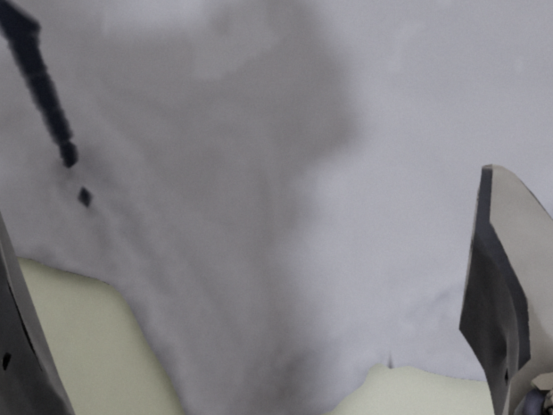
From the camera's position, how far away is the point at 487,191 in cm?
11.6

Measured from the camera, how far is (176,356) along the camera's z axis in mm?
257

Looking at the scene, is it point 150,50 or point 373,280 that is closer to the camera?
point 373,280

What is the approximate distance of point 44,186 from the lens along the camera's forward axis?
27.8cm

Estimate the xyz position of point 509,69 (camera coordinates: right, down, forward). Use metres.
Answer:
(0.074, -0.044, 0.278)

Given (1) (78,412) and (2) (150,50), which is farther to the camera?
(2) (150,50)

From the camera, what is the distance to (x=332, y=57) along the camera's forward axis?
0.936 feet

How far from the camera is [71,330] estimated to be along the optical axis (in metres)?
0.27

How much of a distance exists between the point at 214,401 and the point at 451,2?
150 mm

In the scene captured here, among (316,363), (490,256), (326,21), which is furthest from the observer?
(326,21)

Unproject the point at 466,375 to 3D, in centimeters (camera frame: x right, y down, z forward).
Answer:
(5.5, 4.8, 25.0)

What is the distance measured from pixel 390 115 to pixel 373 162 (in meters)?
0.02

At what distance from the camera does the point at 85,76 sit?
28.9 centimetres

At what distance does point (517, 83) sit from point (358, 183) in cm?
6.1

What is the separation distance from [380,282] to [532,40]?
0.313 feet

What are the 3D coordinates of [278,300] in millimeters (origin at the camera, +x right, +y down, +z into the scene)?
(1, 27, 257)

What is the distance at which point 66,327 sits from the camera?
26.6cm

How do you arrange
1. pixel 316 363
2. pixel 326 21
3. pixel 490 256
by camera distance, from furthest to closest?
1. pixel 326 21
2. pixel 316 363
3. pixel 490 256

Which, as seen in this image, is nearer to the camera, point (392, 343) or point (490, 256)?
point (490, 256)

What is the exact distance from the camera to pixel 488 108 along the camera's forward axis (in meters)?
0.27

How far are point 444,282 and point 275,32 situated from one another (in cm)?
10.1

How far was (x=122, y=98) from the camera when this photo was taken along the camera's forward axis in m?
0.28

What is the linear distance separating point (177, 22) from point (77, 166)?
0.06m
